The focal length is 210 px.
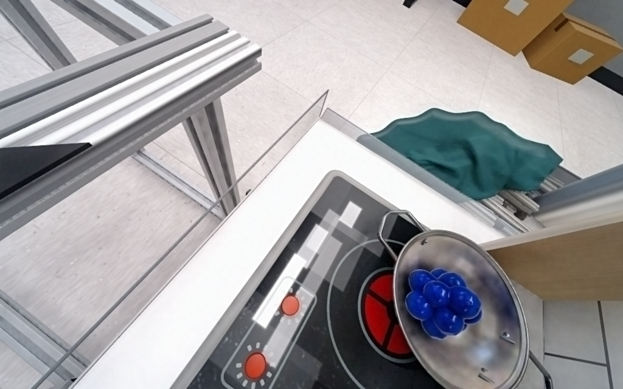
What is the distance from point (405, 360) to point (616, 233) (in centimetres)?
14.7

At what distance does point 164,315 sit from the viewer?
0.418 feet

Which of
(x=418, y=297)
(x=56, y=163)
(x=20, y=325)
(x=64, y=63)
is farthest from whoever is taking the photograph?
(x=20, y=325)

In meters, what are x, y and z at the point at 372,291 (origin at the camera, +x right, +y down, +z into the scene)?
(0.046, 0.073, 0.157)

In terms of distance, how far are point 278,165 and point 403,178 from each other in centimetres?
12.9

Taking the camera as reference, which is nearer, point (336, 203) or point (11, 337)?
point (336, 203)

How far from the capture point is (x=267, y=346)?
0.128 m

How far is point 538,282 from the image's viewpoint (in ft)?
0.587

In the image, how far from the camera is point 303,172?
0.639 feet

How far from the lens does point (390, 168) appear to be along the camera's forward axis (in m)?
0.221

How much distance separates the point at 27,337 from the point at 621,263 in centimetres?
90.0

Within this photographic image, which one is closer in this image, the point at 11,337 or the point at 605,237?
the point at 605,237

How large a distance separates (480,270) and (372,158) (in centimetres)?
13.2

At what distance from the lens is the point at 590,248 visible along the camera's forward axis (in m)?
0.135

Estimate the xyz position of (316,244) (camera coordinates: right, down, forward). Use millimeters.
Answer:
(4, 39, 164)

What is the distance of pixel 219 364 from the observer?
4.73 inches

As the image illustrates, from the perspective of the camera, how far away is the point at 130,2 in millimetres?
208

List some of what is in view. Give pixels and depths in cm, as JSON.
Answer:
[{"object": "blue toy grapes", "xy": [438, 305], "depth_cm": 13.5}]
